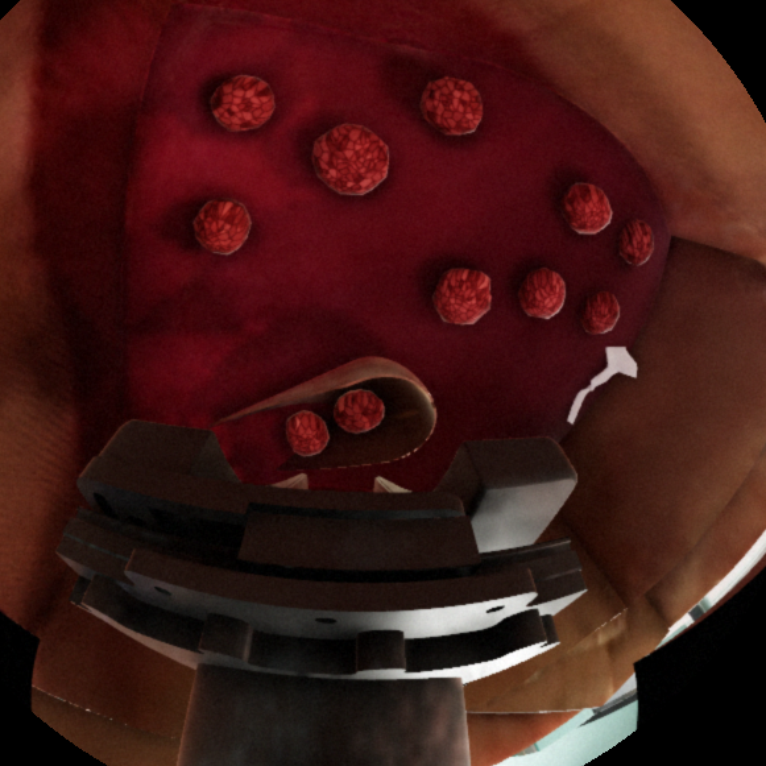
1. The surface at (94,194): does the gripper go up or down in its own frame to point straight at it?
It's up in the gripper's frame.
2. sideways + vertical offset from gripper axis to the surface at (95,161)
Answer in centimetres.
The gripper should go 10.0 centimetres left and 15.6 centimetres up.
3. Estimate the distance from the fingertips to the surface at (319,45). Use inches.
8.2 inches.
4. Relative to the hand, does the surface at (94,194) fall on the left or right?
My answer: left.
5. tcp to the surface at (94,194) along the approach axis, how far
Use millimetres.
Approximately 9 millimetres.
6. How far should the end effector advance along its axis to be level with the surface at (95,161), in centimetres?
Approximately 0.7 centimetres.
